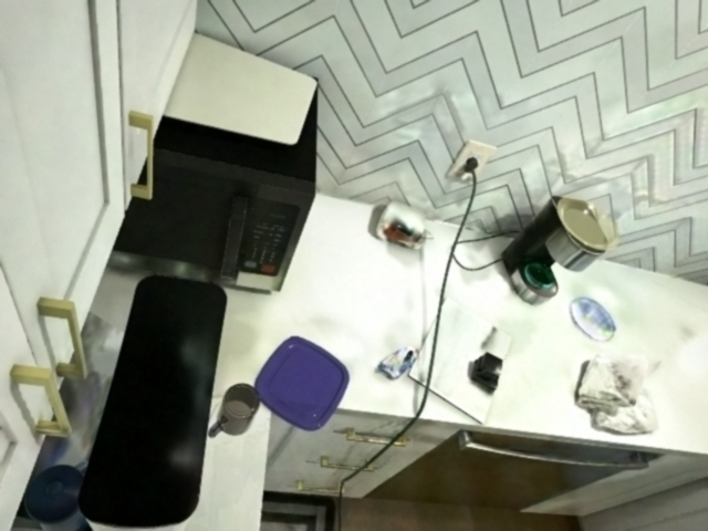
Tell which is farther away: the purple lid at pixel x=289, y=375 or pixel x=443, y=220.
pixel x=443, y=220
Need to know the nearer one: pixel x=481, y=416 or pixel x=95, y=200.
pixel x=95, y=200
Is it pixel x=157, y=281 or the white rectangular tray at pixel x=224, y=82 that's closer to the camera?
pixel x=157, y=281
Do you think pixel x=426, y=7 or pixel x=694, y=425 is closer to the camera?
pixel x=426, y=7
